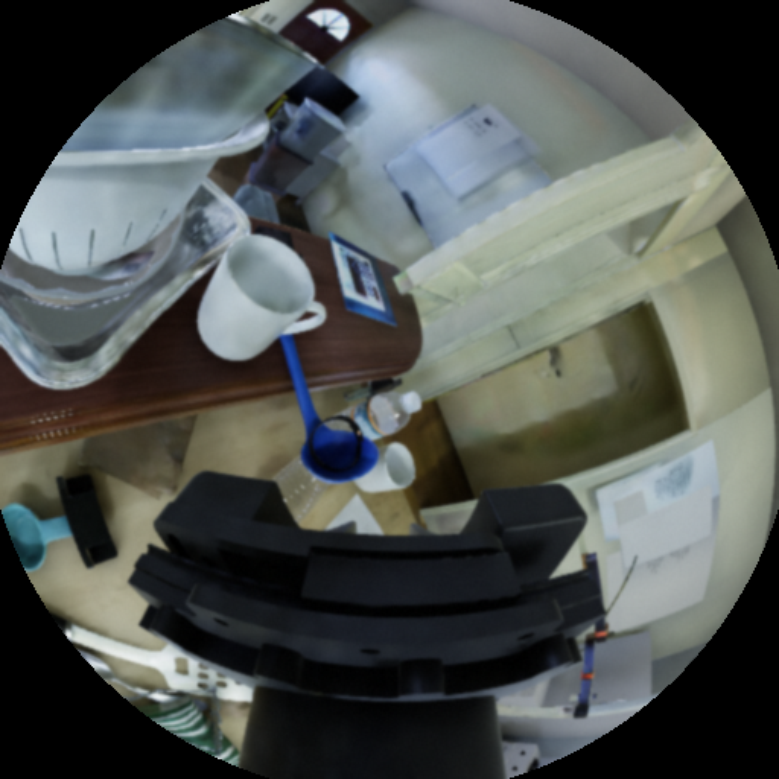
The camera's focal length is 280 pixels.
[request] need to line up on the booklet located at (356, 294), how much each way
[a] 2.2 in right, 4.2 in up
[b] 2.2 in left, 4.2 in up
[c] 2.2 in left, 4.2 in down
[d] 2.2 in right, 4.2 in down
[reply] b
[request] So how far away from us is the booklet in this picture?
[a] 17.6 in
[b] 9.2 in
[reply] a
[request] If I wanted my jaws lined up with the white mug located at (241, 295), how far would I slide sideways?
[a] 3.8 in right
[b] 3.8 in left
[reply] b
[request] Is it a move to the right to line the TCP up with the white colander located at (136, 216)?
[a] Yes
[b] No
[reply] b
[request] From the tips of the fingers, how far is it to the black band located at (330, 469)?
[a] 5.5 in
[b] 2.8 in
[c] 20.7 in
[d] 10.7 in
[reply] a
[request] How far across, left or right, is point (323, 358) from the jaws?
[a] 3.2 in right
[b] 3.2 in left
[reply] b
